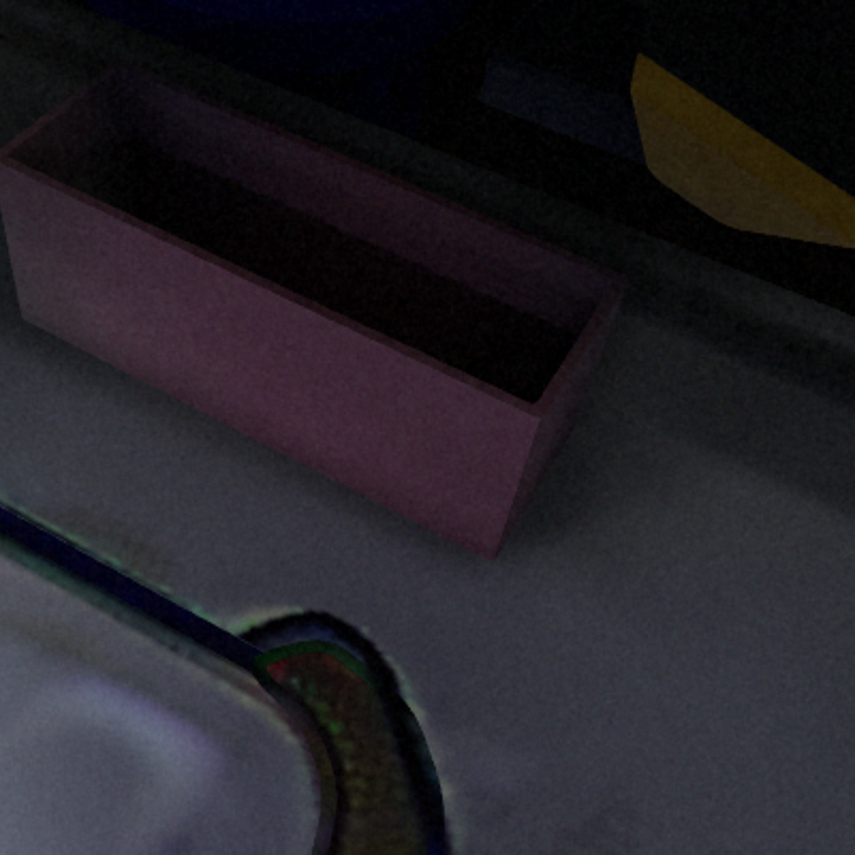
Whats the length of the small rectangular box seen at (x=462, y=396)
Tell me briefly.
=> End to end, the small rectangular box seen at (x=462, y=396) spans about 0.098 metres.
I'm about to grab the small rectangular box seen at (x=462, y=396). How wide is it? Tell me briefly.
=> The real-world width of the small rectangular box seen at (x=462, y=396) is close to 0.047 metres.
